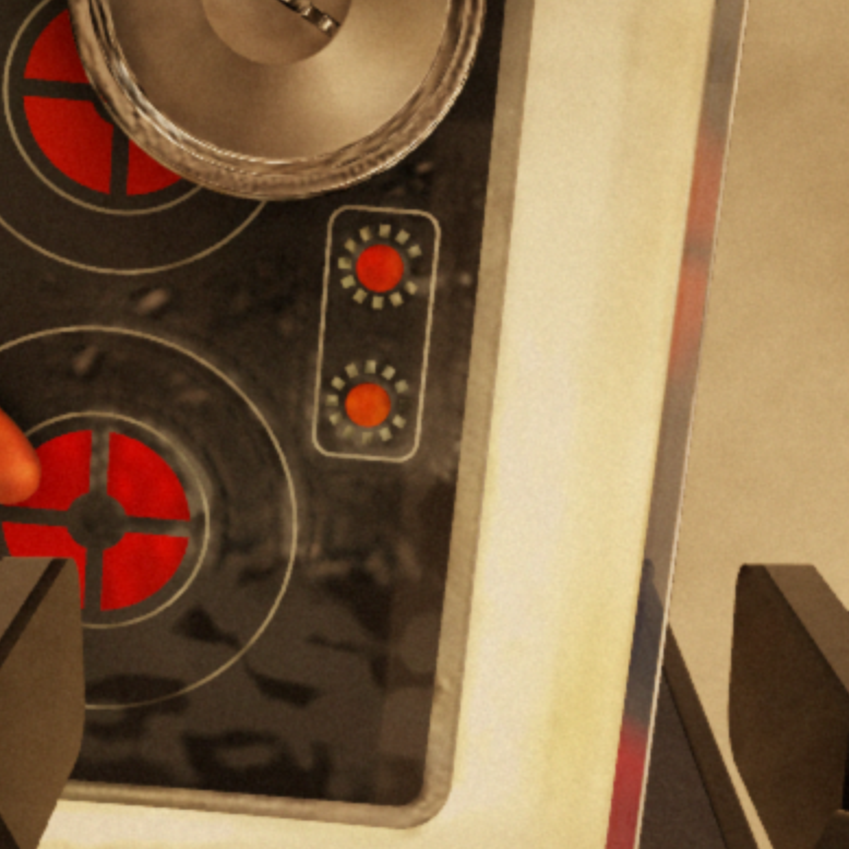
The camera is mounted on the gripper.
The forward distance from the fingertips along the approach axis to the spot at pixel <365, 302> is 23 cm.
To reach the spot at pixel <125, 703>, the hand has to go left.
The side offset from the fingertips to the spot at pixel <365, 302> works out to 1 cm to the left.
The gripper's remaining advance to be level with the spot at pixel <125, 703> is 23 cm.
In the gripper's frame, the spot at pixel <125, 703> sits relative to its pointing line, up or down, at 12 cm down.
